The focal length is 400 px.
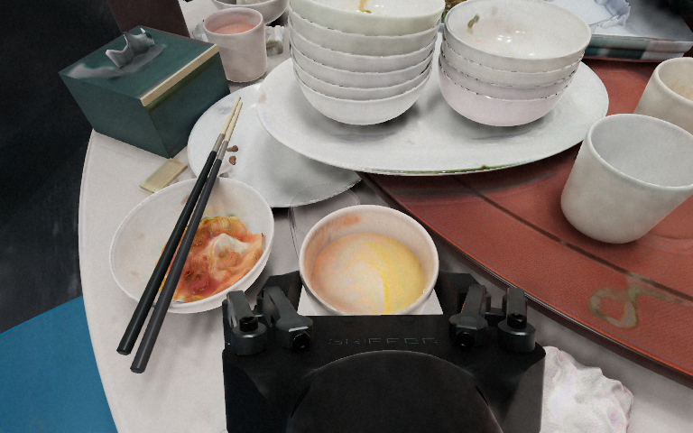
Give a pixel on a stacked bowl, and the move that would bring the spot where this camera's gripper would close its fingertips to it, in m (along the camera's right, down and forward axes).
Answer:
(537, 34), offset (0.159, -0.194, 0.126)

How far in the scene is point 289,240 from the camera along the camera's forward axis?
1.186 ft

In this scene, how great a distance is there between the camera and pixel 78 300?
27.25 inches

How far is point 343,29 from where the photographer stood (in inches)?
10.83

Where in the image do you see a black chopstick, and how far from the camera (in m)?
(161, 314), 0.255 m

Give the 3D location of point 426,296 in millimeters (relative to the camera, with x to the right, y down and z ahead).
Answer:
(38, 38, 194)

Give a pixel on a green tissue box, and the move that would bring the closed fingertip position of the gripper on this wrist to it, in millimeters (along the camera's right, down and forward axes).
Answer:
(188, 69), offset (-173, -183, 178)

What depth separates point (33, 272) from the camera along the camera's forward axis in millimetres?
1255

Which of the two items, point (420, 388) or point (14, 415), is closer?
point (420, 388)

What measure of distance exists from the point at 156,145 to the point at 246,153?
0.095 metres

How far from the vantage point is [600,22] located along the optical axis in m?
0.452

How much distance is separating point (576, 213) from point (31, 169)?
1.887m

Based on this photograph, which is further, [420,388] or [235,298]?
[235,298]

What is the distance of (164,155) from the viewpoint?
432 mm

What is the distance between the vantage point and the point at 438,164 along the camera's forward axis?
0.312m

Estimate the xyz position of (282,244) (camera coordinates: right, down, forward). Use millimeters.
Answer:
(-57, 25, 359)

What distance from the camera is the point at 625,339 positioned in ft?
0.821

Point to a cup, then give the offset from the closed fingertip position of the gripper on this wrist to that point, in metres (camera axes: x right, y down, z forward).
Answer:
[363,267], offset (-0.002, -0.003, -0.003)

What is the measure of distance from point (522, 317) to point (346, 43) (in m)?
0.229

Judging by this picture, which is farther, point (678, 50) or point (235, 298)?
point (678, 50)

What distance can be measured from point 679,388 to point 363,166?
0.875 ft
